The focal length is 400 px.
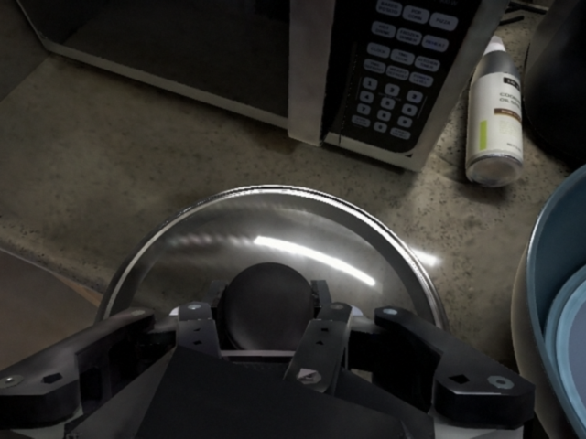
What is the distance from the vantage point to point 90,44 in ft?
1.436

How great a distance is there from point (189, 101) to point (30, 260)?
247mm

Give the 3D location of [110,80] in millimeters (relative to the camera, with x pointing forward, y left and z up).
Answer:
(500, 231, 175)

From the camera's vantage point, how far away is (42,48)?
1.665 ft

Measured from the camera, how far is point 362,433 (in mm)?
59

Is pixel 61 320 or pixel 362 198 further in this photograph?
pixel 61 320

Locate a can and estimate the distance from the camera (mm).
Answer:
[498,106], 422 mm

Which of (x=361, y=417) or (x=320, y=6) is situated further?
(x=320, y=6)

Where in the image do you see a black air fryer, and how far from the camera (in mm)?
[542,41], 475 mm

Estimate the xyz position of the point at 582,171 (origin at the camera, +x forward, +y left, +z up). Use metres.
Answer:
(0.289, -0.206, 0.034)

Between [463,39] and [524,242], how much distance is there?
8.87 inches

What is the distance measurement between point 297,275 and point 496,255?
291 mm

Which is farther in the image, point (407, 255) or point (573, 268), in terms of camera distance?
point (573, 268)

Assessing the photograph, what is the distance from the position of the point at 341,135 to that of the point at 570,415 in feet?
0.932

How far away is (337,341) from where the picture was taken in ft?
0.368

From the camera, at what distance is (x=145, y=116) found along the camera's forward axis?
47.3 centimetres

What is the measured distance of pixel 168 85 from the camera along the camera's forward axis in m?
0.448

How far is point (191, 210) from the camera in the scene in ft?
0.818

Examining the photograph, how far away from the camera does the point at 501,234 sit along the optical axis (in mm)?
408
